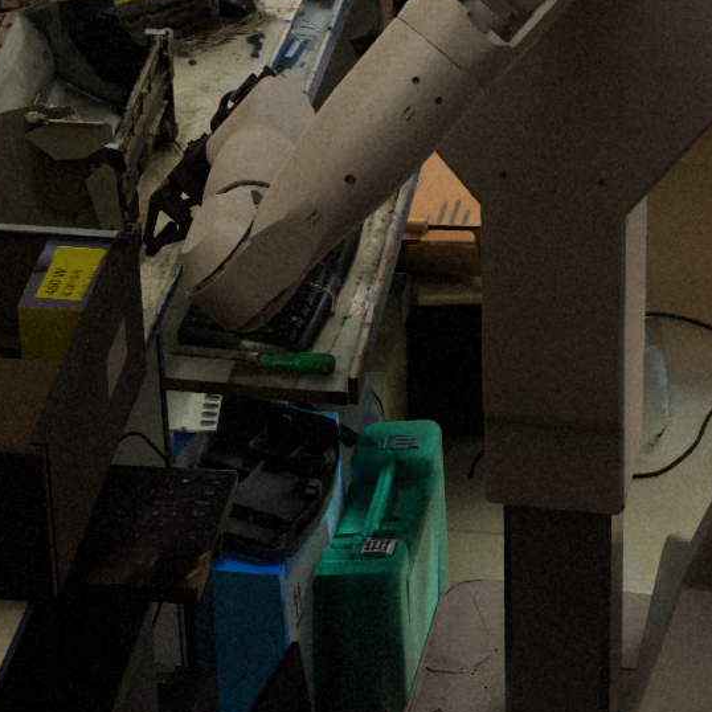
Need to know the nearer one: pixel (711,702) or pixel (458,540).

pixel (711,702)

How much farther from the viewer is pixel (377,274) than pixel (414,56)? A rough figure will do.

72 centimeters

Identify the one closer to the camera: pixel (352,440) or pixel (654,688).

pixel (654,688)

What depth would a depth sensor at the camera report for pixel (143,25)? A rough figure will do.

472 centimeters

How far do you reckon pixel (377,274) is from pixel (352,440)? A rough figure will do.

62 centimeters

